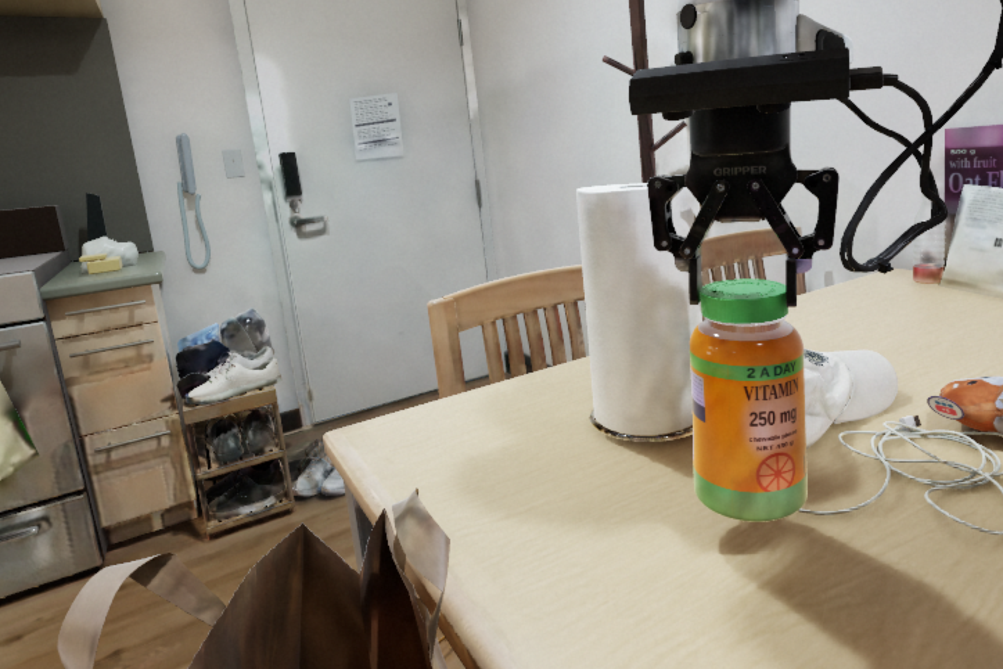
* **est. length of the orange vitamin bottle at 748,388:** 0.16 m.
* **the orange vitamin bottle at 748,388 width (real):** 0.09 m.
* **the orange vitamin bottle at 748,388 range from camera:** 0.50 m.
